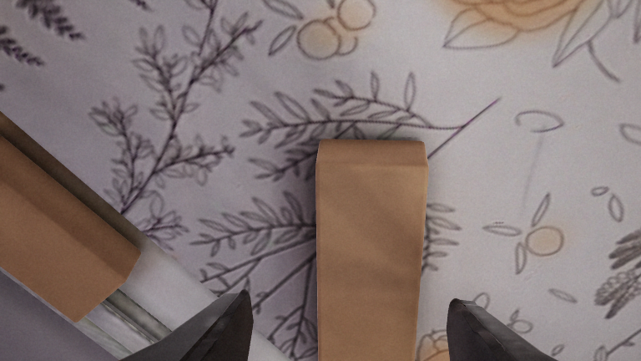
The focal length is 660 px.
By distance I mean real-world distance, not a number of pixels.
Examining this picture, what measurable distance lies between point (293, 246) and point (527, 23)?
0.080 m

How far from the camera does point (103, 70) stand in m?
0.156

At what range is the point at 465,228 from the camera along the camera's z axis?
16.9cm

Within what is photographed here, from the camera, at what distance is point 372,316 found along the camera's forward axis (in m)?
0.165

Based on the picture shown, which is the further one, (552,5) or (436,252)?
(436,252)

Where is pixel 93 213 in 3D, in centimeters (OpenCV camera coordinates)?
(-6.5, 0.9, 18.9)

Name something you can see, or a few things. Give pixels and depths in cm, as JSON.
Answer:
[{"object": "tan block", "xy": [370, 178], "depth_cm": 14.7}]

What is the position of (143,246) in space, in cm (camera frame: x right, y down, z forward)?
(-5.2, 2.0, 19.5)

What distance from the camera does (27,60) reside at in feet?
0.512

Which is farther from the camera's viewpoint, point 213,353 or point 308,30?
point 308,30

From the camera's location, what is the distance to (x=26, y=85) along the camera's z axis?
6.26 inches

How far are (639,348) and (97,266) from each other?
5.98 inches

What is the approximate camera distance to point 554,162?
15.9cm

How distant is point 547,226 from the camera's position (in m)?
0.167

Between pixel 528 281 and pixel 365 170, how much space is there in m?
0.061

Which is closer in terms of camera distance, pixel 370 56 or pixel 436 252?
pixel 370 56

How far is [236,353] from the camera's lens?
0.135 m
